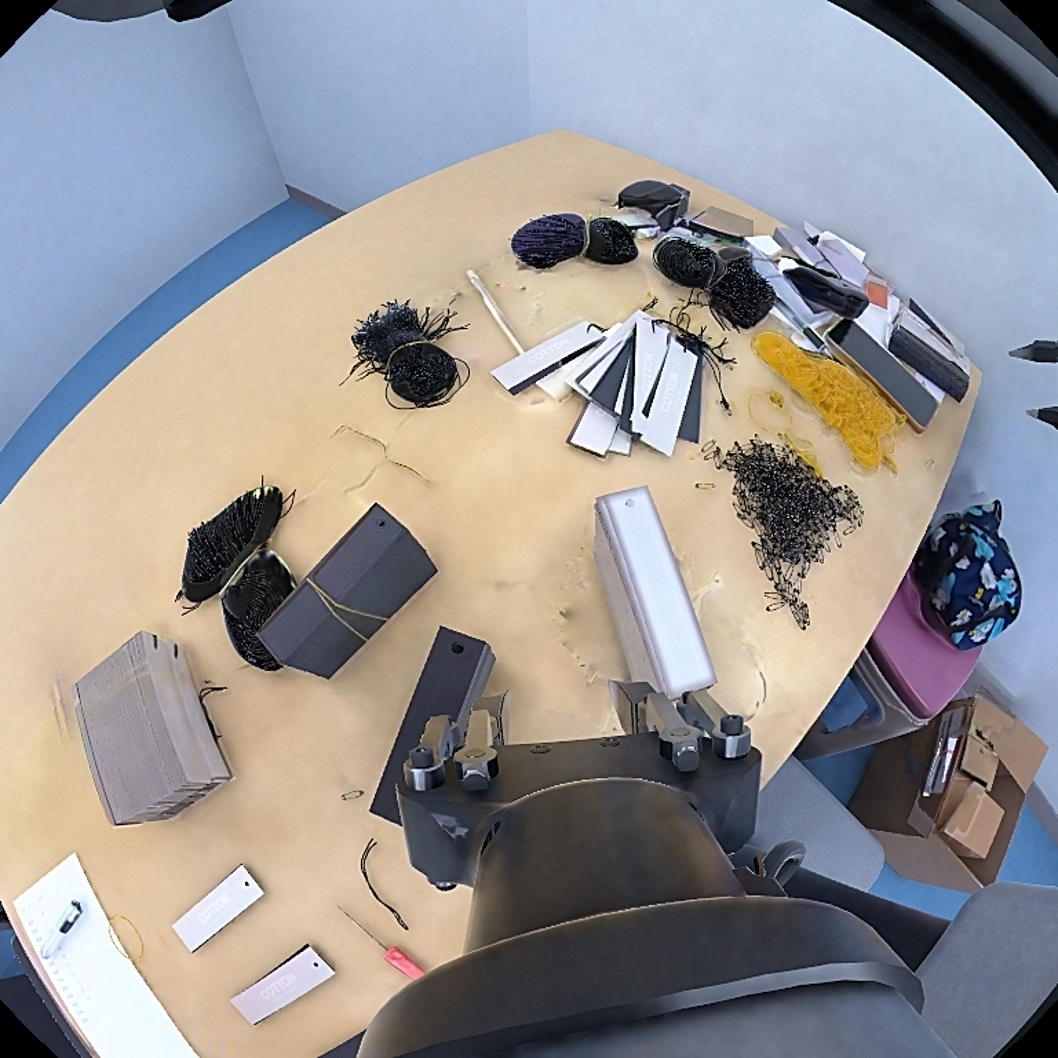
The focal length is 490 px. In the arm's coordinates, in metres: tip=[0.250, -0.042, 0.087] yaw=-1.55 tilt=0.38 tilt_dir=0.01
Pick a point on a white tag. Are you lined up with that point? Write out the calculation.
White tag: at (668, 635)
Going straight down, the gripper lands at: (553, 706)
Offset right in the picture ≈ 0.065 m
Offset up in the picture ≈ 0.026 m
Picture right, in the arm's axes = (cos(yaw), sin(yaw)) = (cos(-1.55), sin(-1.55)) = (0.021, -1.000)
Picture up, in the arm's axes = (-sin(yaw), cos(yaw)) = (1.000, 0.021)
Move = offset right × picture right + offset up × picture up = 0.065 × (0.021, -1.000) + 0.026 × (1.000, 0.021) = (0.027, -0.064) m
New position = tip + move = (0.250, -0.042) + (0.027, -0.064) = (0.277, -0.106) m
Length of the move = √(0.027² + (-0.064)²) = 0.069 m
Lined up (within 0.02 m)? 0.069 ≥ 0.02, so no
